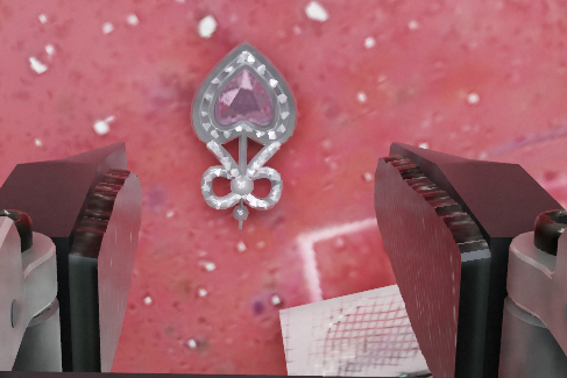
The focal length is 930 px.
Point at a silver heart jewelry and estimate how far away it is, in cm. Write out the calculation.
Position in the image: (219, 99)
Opposite edges: (233, 48), (259, 210)
Span in pixels = sqrt((259 - 233)**2 + (210 - 48)**2) = 164 px
Physical span ~ 3.3 cm
Distance from the camera = focal length * physical span / span in pixels = 930 * 3.3 / 164 = 18.7 cm
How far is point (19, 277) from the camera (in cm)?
8.5
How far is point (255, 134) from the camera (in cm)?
18.4
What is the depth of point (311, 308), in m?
0.19
